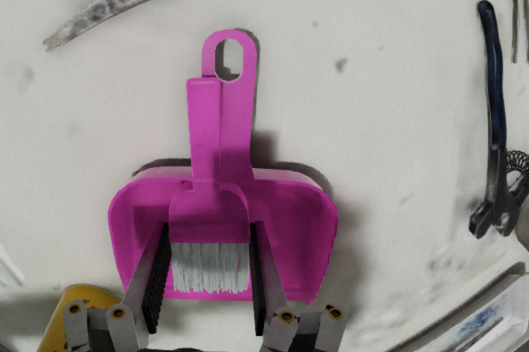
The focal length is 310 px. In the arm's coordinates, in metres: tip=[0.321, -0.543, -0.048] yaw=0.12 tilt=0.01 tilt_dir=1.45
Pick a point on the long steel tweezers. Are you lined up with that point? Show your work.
Long steel tweezers: at (516, 4)
Spot straight below the gripper: (210, 227)
Gap right in the picture ~ 0.189 m
Gap up in the picture ~ 0.162 m
Picture right, in the arm's axes = (cos(yaw), sin(yaw)) = (cos(0.12), sin(0.12)) = (0.993, 0.120)
Picture up, in the arm's axes = (-sin(yaw), cos(yaw)) = (-0.120, 0.993)
Move = gap right * picture right + gap up * picture up = 0.189 * (0.993, 0.120) + 0.162 * (-0.120, 0.993) = (0.168, 0.184) m
New position = tip + move = (0.321, -0.543) + (0.168, 0.184) = (0.489, -0.359) m
Length of the move = sqrt(0.168**2 + 0.184**2) = 0.249 m
Lined up (within 0.02 m)? 0.249 >= 0.02, so no
